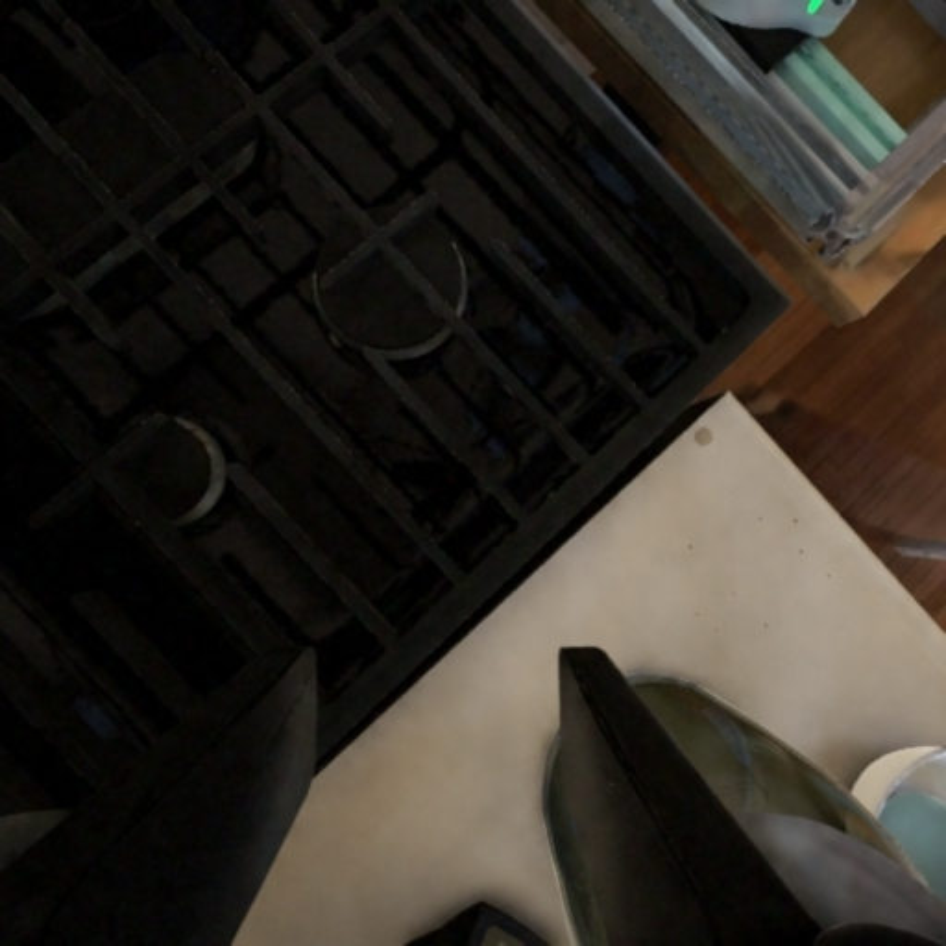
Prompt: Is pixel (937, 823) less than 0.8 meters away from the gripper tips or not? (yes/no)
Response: Yes

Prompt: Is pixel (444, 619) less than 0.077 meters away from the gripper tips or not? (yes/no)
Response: No

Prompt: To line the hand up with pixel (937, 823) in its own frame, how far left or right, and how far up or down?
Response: Right: 0.286 meters and down: 0.169 meters

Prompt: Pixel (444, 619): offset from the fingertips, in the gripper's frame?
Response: Left: 0.010 meters, down: 0.040 meters and forward: 0.147 meters

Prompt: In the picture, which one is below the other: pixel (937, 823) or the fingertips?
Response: Pixel (937, 823)

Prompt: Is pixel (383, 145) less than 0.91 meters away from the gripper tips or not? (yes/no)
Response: Yes

